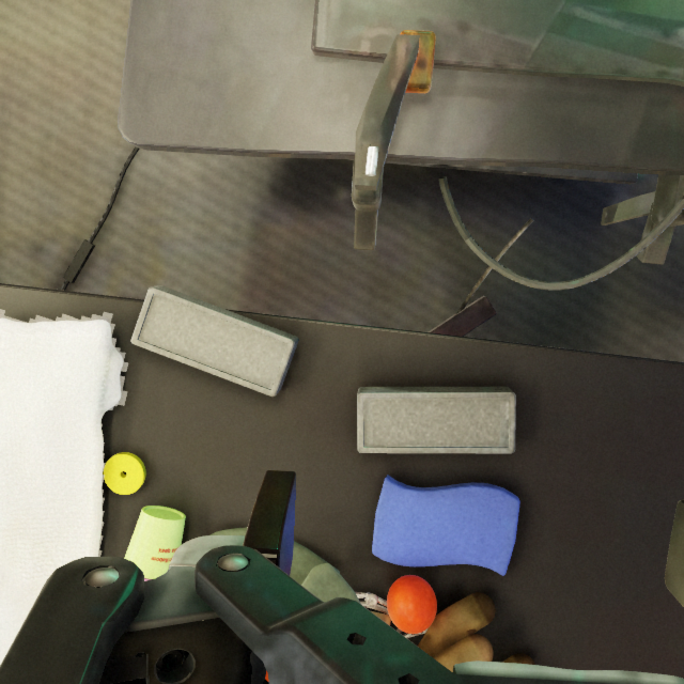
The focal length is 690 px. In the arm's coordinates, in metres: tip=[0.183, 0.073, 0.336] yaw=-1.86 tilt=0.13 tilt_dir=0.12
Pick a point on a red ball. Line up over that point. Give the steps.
Red ball: at (417, 594)
Going straight down, the gripper lands at: (409, 337)
Gap right in the image ≈ 0.018 m
Gap up in the image ≈ -0.201 m
Image right, in the arm's axes = (cos(yaw), sin(yaw)) = (cos(-1.86), sin(-1.86)) = (-0.285, -0.958)
Image up, in the arm's axes = (-sin(yaw), cos(yaw)) = (0.958, -0.285)
Move = gap right × image right + gap up × image up = 0.018 × (-0.285, -0.958) + (-0.201) × (0.958, -0.285) = (-0.198, 0.040) m
Goal = tip + move = (0.183, 0.073) + (-0.198, 0.040) = (-0.015, 0.113) m
Distance to move = √((-0.198)² + 0.040²) = 0.202 m
Lined up before moving (within 0.02 m)? 0.202 ≥ 0.02, so no
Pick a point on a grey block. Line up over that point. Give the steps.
Grey block: at (398, 417)
Going straight down, the gripper lands at: (409, 337)
Gap right in the image ≈ -0.006 m
Gap up in the image ≈ -0.062 m
Image right, in the arm's axes = (cos(yaw), sin(yaw)) = (cos(-1.86), sin(-1.86)) = (-0.285, -0.958)
Image up, in the arm's axes = (-sin(yaw), cos(yaw)) = (0.958, -0.285)
Move = gap right × image right + gap up × image up = -0.006 × (-0.285, -0.958) + (-0.062) × (0.958, -0.285) = (-0.058, 0.023) m
Goal = tip + move = (0.183, 0.073) + (-0.058, 0.023) = (0.125, 0.096) m
Distance to move = √((-0.058)² + 0.023²) = 0.062 m
Lined up before moving (within 0.02 m)? 0.062 ≥ 0.02, so no
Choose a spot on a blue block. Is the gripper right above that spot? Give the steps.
Blue block: at (491, 533)
Going straight down, the gripper lands at: (409, 337)
Gap right in the image ≈ 0.077 m
Gap up in the image ≈ -0.156 m
Image right, in the arm's axes = (cos(yaw), sin(yaw)) = (cos(-1.86), sin(-1.86)) = (-0.285, -0.958)
Image up, in the arm's axes = (-sin(yaw), cos(yaw)) = (0.958, -0.285)
Move = gap right × image right + gap up × image up = 0.077 × (-0.285, -0.958) + (-0.156) × (0.958, -0.285) = (-0.171, -0.029) m
Goal = tip + move = (0.183, 0.073) + (-0.171, -0.029) = (0.012, 0.044) m
Distance to move = √((-0.171)² + (-0.029)²) = 0.173 m
Lined up (within 0.02 m)? 0.173 ≥ 0.02, so no
